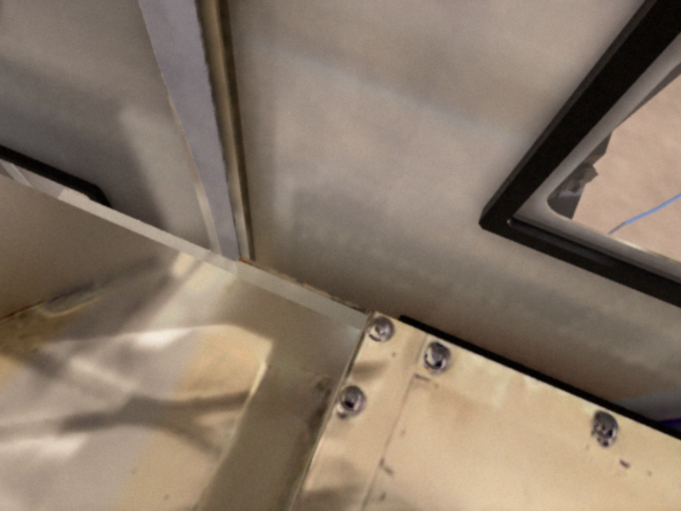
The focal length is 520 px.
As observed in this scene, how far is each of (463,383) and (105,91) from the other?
229 mm

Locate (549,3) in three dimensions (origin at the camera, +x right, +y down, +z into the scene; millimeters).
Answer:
(54, -65, 137)

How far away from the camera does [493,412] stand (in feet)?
0.808

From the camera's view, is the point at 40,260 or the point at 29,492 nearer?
the point at 29,492

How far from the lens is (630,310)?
0.826 ft

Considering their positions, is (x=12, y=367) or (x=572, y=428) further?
(x=12, y=367)

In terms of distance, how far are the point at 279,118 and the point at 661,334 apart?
0.210m

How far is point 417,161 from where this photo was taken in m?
0.214

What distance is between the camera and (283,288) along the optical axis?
0.939 ft

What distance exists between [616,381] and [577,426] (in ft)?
0.334

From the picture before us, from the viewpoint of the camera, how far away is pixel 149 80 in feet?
0.775

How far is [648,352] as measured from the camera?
282 millimetres

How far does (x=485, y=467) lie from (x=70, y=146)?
315 millimetres

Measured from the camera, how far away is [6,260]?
28.9 cm

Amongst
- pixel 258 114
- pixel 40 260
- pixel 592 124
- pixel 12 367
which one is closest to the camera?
pixel 592 124

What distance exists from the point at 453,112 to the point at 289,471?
191mm

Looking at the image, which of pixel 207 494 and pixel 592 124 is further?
pixel 207 494

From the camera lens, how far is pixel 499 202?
205mm

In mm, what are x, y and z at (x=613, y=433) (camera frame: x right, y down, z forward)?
(125, 82, 246)

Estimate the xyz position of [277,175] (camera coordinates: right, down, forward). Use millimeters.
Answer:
(-32, -41, 267)

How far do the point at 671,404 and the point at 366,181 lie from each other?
9.61 inches

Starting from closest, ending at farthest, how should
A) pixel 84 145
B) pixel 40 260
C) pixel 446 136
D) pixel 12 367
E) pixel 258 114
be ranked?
pixel 446 136
pixel 258 114
pixel 12 367
pixel 40 260
pixel 84 145

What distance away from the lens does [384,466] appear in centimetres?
23.2
